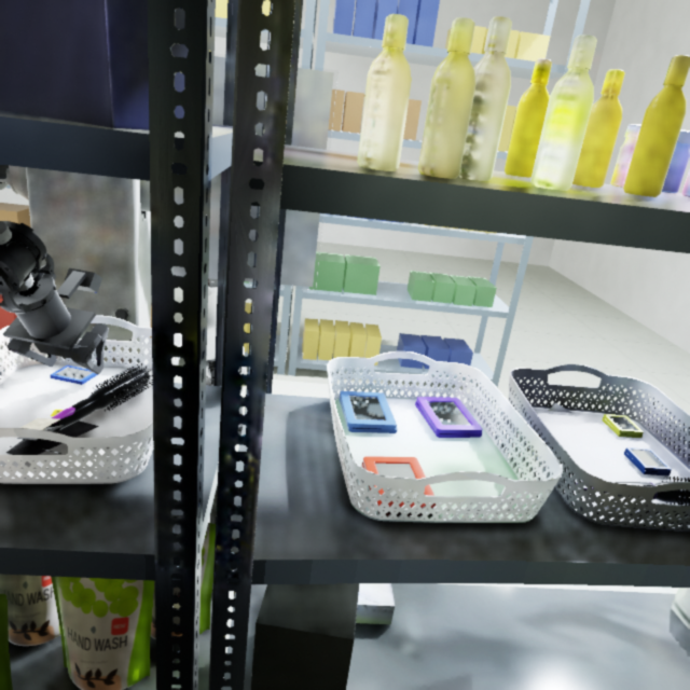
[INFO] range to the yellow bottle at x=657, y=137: 55.8cm
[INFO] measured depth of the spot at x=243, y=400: 47.7cm
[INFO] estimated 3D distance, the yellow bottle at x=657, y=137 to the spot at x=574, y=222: 20.7cm
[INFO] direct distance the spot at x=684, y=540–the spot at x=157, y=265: 67.1cm
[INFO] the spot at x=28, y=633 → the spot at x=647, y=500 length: 88.5cm
